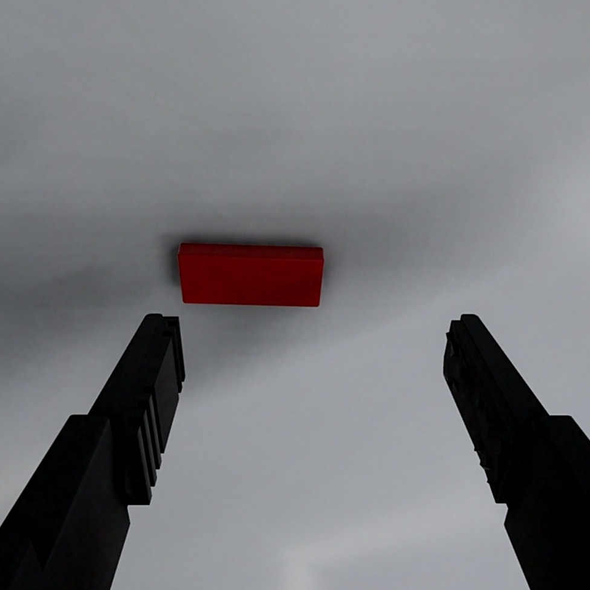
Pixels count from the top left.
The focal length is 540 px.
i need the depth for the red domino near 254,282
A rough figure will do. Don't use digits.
Sixteen centimetres.

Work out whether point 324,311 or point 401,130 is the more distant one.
Point 324,311.

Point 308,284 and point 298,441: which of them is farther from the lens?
Point 298,441.

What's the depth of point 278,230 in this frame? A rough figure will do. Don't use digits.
Sixteen centimetres.

